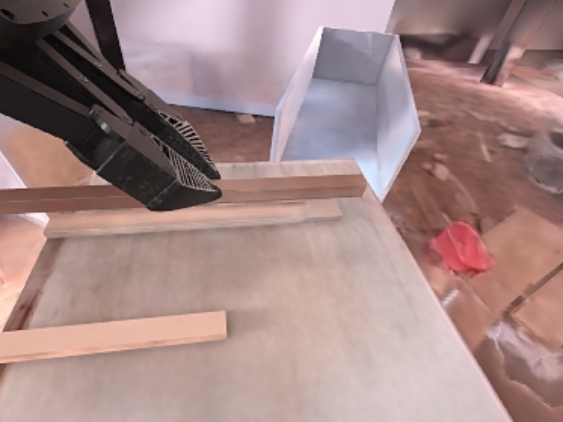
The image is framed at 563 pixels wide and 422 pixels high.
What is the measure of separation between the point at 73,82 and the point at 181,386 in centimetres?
21.1

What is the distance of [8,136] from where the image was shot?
95.6cm

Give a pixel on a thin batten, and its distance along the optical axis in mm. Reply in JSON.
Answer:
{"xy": [8, 198], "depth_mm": 176}

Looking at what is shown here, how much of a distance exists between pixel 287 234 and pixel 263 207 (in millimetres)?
43

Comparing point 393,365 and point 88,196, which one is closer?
point 88,196

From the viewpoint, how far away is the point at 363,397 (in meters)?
0.23

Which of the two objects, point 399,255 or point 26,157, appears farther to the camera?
point 26,157

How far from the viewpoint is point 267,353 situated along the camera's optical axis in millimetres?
239

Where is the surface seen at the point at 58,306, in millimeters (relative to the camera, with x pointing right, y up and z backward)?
(-198, -83, -239)

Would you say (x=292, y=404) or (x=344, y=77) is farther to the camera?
(x=344, y=77)

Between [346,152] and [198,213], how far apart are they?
934 millimetres

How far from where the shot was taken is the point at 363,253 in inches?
12.67

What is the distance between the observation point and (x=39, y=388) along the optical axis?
0.649 feet

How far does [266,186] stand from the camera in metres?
0.21

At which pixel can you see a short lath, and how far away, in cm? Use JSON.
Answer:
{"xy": [206, 321], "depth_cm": 23.7}

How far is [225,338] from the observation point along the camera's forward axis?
0.24 m

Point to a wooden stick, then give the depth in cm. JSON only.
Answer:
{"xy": [234, 220], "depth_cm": 31.9}

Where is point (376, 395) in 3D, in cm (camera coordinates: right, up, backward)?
(6.8, -13.5, -23.0)

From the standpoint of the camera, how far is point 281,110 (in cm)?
80.0

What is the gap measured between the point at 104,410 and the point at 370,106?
1.54m
